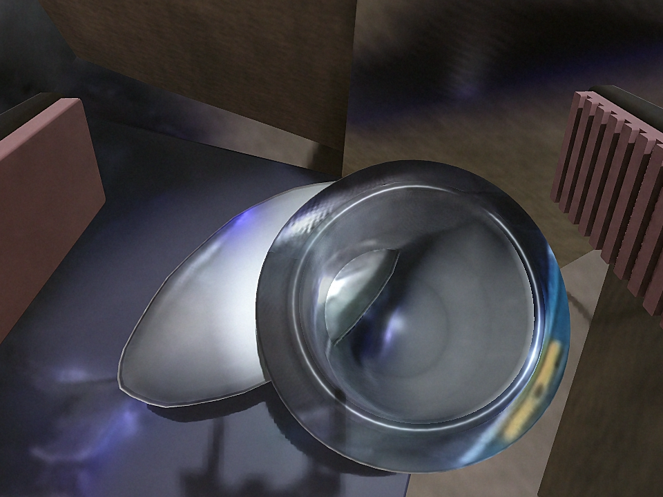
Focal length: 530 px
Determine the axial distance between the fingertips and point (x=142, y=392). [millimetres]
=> 234
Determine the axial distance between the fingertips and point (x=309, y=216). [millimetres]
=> 306
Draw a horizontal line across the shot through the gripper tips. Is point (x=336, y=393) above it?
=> no
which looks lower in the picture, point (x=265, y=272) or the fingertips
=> point (x=265, y=272)
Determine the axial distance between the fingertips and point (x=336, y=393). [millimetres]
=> 187
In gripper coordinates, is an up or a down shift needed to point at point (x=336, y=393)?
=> down
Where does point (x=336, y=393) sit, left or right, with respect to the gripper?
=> right
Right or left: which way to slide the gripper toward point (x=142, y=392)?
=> left
